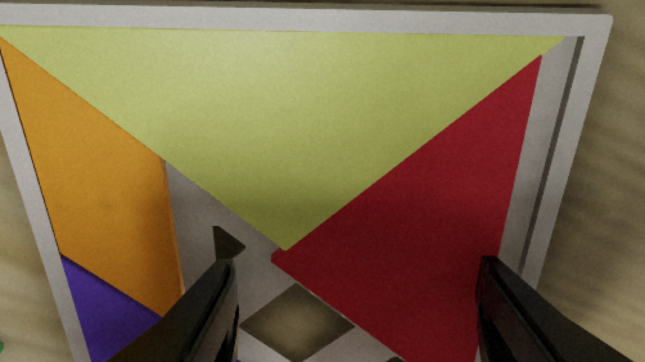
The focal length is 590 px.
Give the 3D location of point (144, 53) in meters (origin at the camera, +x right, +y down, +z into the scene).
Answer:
(-0.036, -0.026, 0.120)

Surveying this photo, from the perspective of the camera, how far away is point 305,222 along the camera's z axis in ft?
0.473

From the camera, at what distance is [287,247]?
148 mm

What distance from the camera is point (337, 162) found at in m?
0.134

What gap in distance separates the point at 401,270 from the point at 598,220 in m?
0.052

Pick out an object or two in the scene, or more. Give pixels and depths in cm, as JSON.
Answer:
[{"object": "white tangram board", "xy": [553, 137], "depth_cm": 13.3}]

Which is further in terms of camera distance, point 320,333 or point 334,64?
point 320,333

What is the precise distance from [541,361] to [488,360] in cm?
3.6

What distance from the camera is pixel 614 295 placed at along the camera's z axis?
0.166m

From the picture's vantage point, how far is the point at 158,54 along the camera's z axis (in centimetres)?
12.0

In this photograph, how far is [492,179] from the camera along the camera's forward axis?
0.447ft

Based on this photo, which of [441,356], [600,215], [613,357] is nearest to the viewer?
[613,357]

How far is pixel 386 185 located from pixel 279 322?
60 mm

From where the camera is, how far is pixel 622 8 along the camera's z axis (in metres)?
0.120

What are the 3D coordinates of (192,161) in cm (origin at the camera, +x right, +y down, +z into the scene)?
(-2.9, -0.5, 13.4)

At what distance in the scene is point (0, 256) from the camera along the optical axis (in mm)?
160

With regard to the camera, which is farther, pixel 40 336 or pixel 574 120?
pixel 40 336
